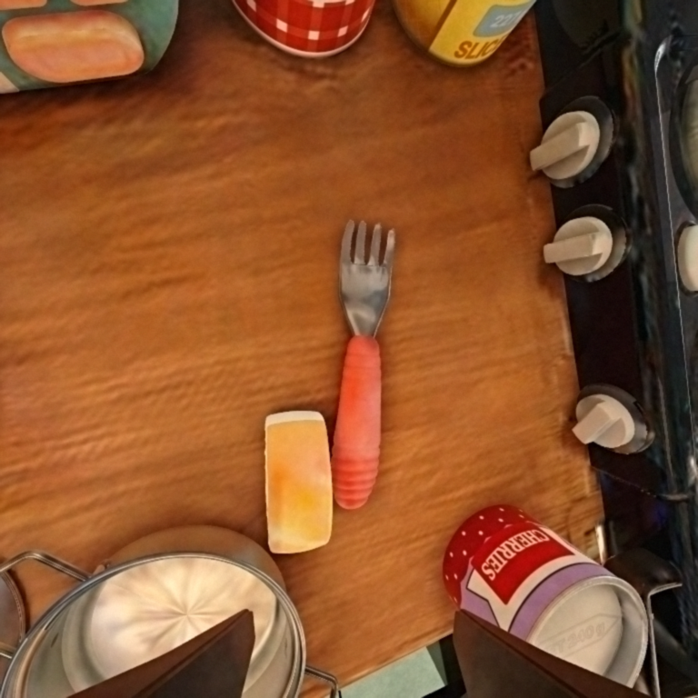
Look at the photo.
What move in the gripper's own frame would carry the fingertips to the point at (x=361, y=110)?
0.4 centimeters to the right; 17.0 centimeters up; 10.0 centimeters forward
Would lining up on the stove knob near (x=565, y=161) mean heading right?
yep
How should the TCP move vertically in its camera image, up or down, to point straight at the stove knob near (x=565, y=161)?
up
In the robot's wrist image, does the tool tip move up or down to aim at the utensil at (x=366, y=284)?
up
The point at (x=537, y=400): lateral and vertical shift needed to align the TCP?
10.6 centimeters to the right; 2.7 centimeters up
